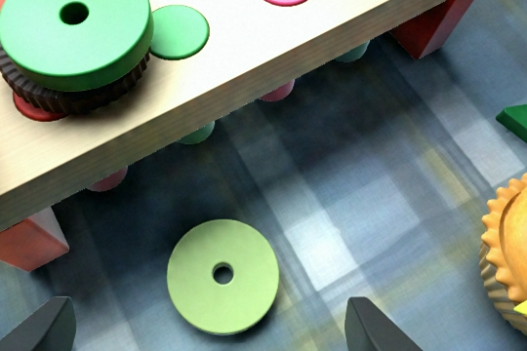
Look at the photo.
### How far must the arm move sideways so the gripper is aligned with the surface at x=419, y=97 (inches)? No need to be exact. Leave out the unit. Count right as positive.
4

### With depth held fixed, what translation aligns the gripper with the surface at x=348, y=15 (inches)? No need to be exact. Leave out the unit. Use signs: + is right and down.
2, -2

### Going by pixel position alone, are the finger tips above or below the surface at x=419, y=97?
below

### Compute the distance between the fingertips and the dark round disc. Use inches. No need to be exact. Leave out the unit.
3

